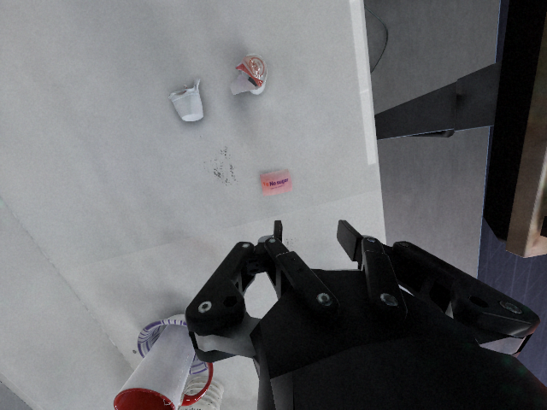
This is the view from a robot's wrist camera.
1. closer to camera: the small creamer cup located at [255, 72] or the pink packet located at [278, 181]?
The small creamer cup
2. Camera distance of the surface at [297, 394] (millimetres)?
37 mm
3. What is the depth value of the small white cup located at [192, 105] (millimetres)?
209 mm
